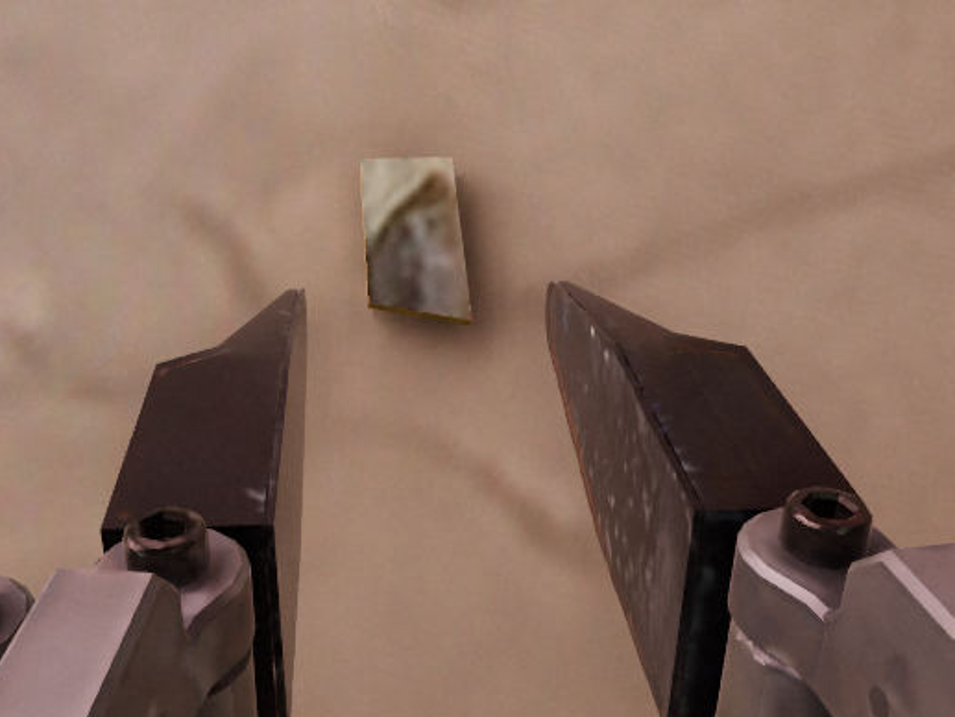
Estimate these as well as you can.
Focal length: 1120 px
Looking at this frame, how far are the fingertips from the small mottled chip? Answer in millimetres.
The distance from the fingertips to the small mottled chip is 26 mm.
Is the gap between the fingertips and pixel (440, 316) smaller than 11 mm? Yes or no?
No.
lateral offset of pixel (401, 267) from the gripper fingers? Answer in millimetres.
The side offset from the fingertips to pixel (401, 267) works out to 2 mm to the left.
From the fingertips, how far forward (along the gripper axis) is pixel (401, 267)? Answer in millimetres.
Pixel (401, 267) lies ahead of the gripper tips, along the gripper axis, by 23 mm.
